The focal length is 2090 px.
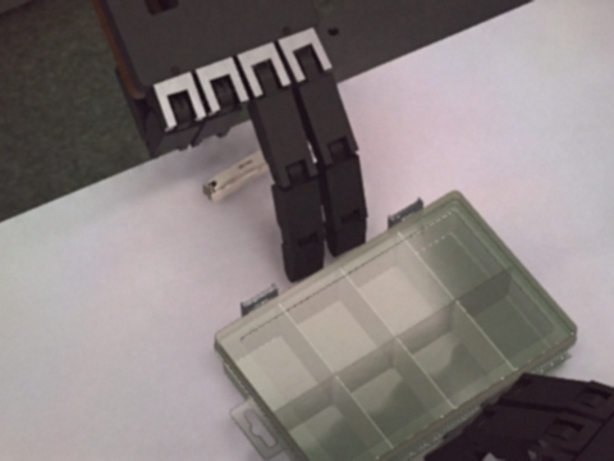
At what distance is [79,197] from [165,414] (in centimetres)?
17.8

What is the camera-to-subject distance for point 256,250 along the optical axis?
4.654 ft

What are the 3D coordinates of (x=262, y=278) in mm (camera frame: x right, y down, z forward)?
(-30, 32, 1407)

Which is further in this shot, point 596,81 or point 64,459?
point 596,81

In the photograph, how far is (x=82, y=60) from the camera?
2.31m

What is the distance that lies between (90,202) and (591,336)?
353 millimetres

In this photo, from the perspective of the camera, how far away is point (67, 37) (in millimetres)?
2325

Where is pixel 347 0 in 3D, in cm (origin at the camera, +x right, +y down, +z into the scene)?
(3.5, -20.2, 184.1)

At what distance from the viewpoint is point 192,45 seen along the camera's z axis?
1.30 metres

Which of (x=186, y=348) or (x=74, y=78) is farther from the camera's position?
(x=74, y=78)

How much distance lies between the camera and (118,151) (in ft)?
7.36

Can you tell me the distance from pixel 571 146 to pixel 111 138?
2.898 ft

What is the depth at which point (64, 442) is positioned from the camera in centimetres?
134.2

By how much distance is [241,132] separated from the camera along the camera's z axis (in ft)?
4.82

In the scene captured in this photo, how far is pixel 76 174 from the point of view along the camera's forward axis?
2.23m

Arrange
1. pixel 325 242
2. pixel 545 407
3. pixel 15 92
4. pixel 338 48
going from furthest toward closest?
1. pixel 15 92
2. pixel 338 48
3. pixel 325 242
4. pixel 545 407

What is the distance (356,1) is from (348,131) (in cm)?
52.6

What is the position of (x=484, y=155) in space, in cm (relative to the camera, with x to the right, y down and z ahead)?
(12.4, -5.2, 145.9)

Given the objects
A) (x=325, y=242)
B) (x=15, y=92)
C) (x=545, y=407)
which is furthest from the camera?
(x=15, y=92)

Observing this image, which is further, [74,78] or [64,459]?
[74,78]

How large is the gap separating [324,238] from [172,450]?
6.61 inches

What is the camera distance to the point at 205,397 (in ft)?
4.46

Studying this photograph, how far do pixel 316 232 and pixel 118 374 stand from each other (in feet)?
0.52
